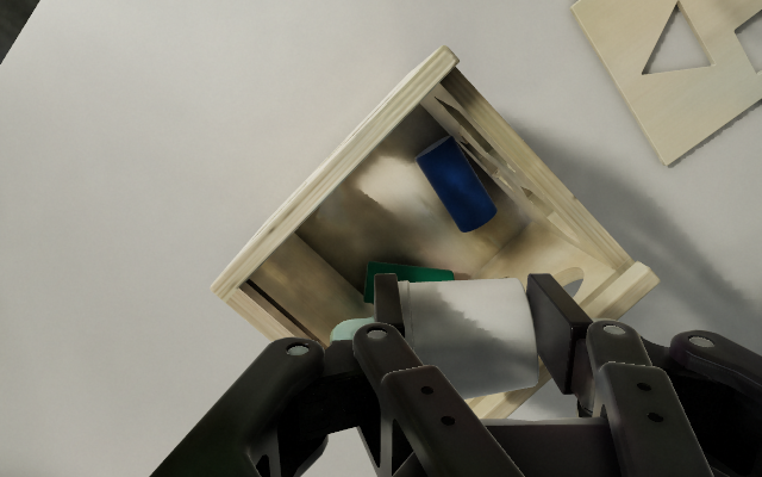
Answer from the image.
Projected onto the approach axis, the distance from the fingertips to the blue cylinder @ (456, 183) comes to 0.156 m.
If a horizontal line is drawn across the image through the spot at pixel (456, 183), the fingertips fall below it.
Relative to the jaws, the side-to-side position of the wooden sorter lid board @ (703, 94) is 0.197 m to the right.
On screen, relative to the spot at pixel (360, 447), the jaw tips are higher.
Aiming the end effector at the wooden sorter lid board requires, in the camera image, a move up.
